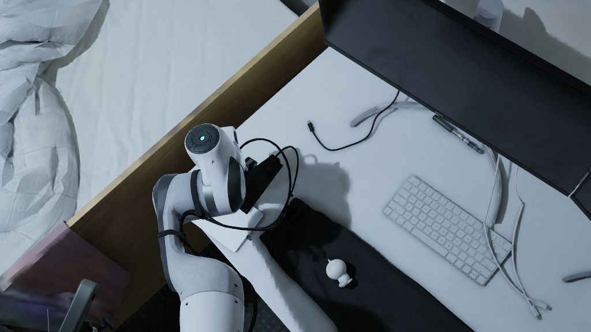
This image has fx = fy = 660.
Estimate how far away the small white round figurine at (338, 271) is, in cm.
143.0
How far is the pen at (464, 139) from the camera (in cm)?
156.2
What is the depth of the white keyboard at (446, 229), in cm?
145.7
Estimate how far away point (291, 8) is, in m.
2.53
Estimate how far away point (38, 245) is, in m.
1.58
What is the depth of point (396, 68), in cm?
134.1
